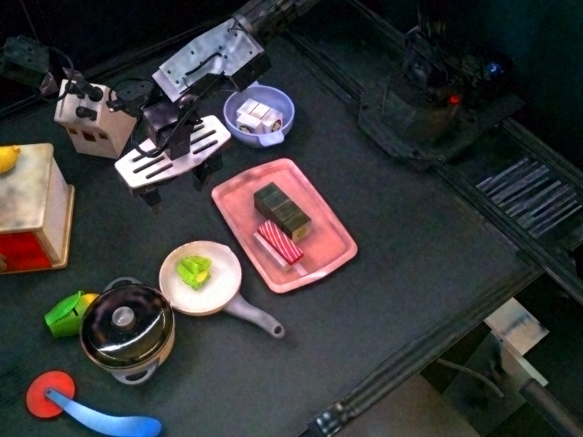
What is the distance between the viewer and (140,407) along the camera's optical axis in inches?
28.46

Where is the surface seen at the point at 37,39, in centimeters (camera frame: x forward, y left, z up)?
(93.6, 41.8, 29.4)

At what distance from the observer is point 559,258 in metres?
0.862

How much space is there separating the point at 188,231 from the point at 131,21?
0.431m

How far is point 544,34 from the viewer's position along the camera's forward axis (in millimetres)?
938

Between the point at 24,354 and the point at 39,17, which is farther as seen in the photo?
the point at 39,17

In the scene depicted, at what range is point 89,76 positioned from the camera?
1.048 metres

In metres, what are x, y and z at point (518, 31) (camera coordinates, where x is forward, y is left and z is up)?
(1.001, -0.399, 0.329)

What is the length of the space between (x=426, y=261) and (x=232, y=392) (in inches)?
13.52

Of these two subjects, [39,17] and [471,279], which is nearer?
[471,279]

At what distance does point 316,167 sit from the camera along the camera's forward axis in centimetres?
95.5

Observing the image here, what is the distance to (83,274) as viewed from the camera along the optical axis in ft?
2.722

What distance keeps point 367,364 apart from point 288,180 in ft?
1.076

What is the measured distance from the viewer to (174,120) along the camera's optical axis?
2.114 feet

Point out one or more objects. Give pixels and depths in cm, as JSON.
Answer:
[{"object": "toy tray", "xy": [332, 237], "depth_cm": 87.2}, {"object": "toy frying pan", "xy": [181, 293], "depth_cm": 81.2}, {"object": "green sushi slice", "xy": [279, 200], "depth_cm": 86.4}, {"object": "toy corn cob", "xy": [63, 313], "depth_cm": 75.1}, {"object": "toy lid", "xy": [123, 325], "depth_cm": 69.5}, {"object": "toy pizza cutter", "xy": [53, 400], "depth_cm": 71.1}]

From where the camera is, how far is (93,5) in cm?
96.7

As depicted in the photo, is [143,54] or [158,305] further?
[143,54]

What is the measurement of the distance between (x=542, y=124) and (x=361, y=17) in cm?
42.6
